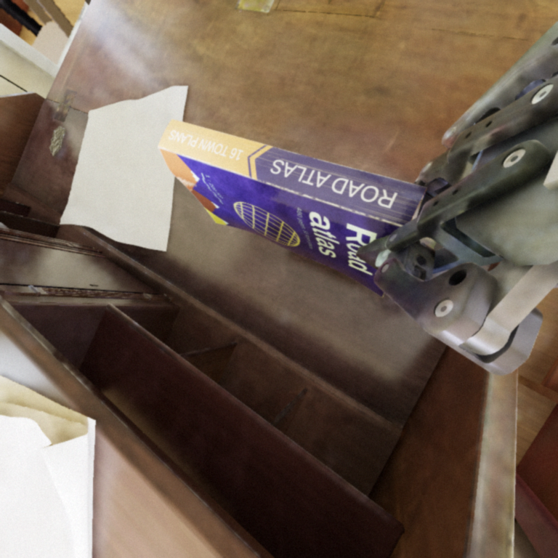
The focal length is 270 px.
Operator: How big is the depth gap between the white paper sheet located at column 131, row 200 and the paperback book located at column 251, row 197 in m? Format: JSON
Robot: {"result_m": 0.32}
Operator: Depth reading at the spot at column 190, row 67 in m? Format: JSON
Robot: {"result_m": 0.51}
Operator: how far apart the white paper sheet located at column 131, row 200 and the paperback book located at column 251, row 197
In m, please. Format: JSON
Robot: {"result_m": 0.43}
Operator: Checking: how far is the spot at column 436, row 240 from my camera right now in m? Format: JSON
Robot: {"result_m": 0.11}
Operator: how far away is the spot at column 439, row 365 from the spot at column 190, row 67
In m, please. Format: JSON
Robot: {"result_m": 0.63}
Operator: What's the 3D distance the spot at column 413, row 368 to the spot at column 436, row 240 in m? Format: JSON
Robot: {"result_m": 0.27}
